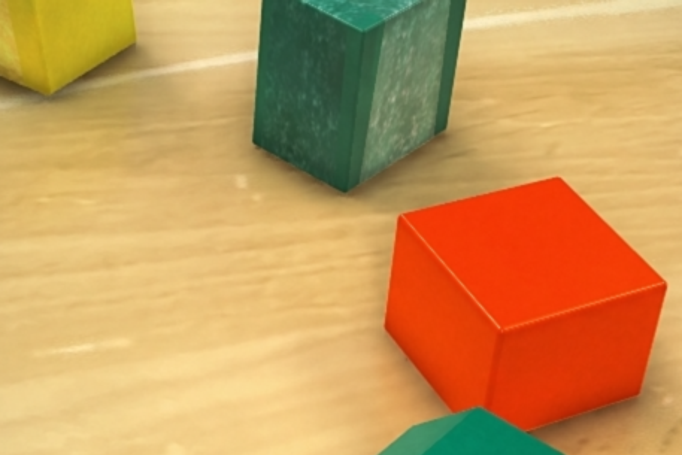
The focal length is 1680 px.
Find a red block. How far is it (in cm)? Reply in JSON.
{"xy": [569, 284], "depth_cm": 29.4}
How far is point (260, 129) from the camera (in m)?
0.360
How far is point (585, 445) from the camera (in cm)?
30.4
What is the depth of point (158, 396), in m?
0.299
